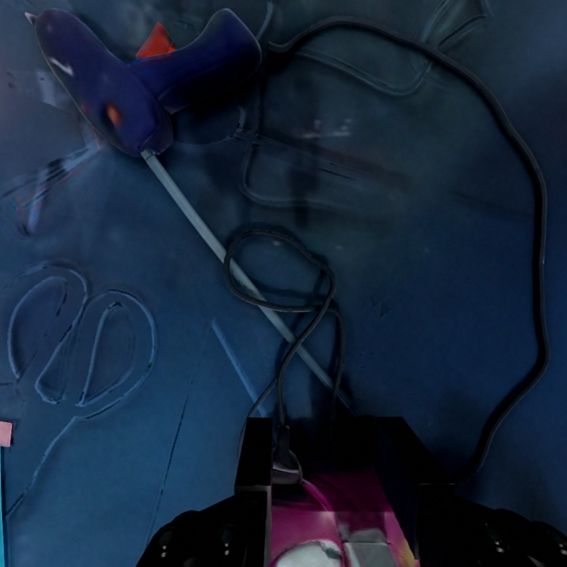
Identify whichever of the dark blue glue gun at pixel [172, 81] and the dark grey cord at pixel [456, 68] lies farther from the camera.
dark grey cord
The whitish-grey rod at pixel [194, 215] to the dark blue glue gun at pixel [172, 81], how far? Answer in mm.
81
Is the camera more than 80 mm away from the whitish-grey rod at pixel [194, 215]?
yes
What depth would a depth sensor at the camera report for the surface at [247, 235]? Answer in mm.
145
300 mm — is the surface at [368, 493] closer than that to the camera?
yes
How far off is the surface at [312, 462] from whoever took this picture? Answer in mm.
163
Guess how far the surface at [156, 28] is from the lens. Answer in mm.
122
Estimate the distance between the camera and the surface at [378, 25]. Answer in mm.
138
